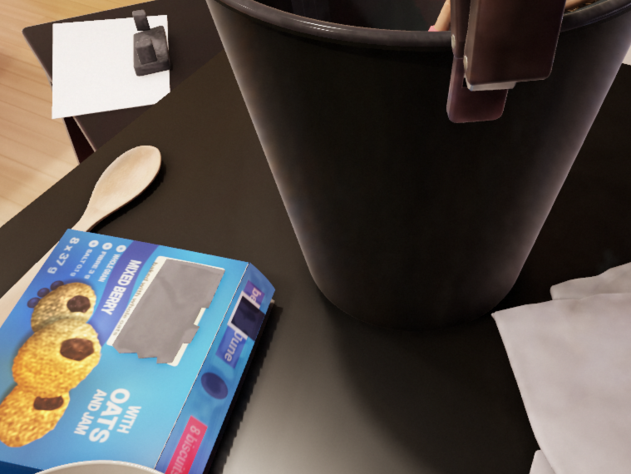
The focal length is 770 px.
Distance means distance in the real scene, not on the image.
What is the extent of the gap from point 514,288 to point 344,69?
286 millimetres

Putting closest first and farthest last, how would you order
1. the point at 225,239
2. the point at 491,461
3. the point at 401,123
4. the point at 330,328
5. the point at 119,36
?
1. the point at 401,123
2. the point at 491,461
3. the point at 330,328
4. the point at 225,239
5. the point at 119,36

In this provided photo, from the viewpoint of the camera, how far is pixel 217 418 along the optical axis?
49.2 centimetres

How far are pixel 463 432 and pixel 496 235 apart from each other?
0.132 meters

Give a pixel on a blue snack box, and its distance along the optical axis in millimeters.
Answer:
[154,338], 517 millimeters

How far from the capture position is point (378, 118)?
37.9 cm

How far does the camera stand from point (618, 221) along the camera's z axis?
0.624 meters

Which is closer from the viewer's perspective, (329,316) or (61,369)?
(61,369)

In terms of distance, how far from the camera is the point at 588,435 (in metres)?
0.459

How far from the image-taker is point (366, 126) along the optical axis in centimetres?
38.7

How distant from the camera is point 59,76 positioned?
139.5cm

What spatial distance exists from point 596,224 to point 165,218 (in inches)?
14.24

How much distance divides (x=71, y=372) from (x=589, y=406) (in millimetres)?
331

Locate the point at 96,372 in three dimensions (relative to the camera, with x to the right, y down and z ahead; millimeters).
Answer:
(-142, 88, 501)

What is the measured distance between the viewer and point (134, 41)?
4.665 ft

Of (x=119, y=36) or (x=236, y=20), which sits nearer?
(x=236, y=20)

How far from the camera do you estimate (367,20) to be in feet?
1.934

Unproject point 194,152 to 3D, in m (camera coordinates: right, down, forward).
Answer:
(-0.113, -0.079, 0.723)
